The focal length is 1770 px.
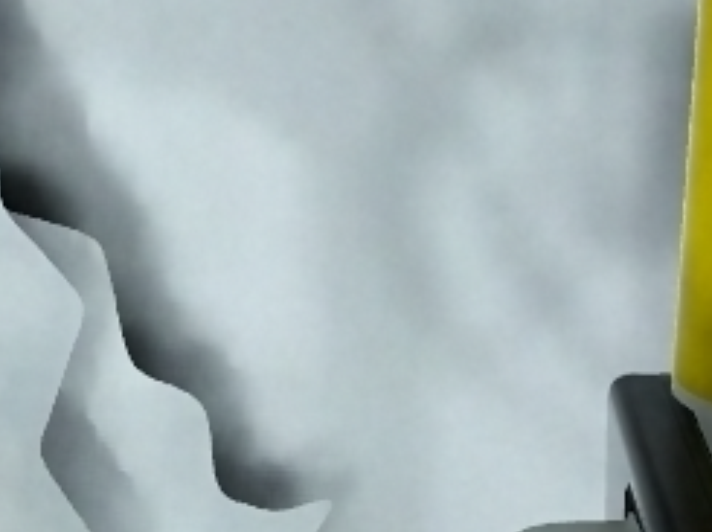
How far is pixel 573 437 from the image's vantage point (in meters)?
0.251

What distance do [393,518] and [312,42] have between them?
7.1cm

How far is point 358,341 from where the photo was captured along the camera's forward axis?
0.814 feet

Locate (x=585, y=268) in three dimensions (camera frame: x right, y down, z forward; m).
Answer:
(0.032, 0.000, 0.243)

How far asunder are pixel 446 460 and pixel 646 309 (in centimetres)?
3.6

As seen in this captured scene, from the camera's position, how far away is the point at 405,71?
235mm

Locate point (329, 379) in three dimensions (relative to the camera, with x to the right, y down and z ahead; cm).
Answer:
(-0.4, 1.6, 25.0)

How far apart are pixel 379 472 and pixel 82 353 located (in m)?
0.047

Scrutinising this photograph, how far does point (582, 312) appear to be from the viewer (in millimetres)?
245

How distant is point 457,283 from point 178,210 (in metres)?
0.040

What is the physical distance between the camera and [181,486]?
244mm

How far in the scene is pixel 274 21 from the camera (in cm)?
23.4

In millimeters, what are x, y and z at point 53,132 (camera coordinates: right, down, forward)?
(-41, -18, 240)

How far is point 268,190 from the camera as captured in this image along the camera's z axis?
9.51 inches

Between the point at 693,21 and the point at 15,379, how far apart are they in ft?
0.327

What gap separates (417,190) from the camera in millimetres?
241

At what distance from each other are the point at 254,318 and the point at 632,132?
0.058 metres

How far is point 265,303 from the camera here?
247 millimetres
